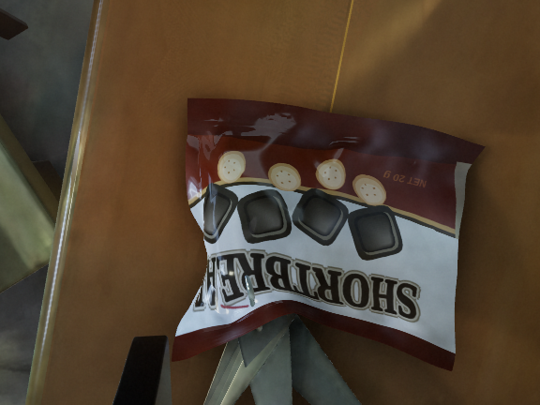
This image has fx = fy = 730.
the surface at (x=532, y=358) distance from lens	0.263 meters
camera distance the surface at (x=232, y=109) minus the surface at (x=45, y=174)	-0.152 meters
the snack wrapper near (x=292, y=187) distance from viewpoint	0.229 meters
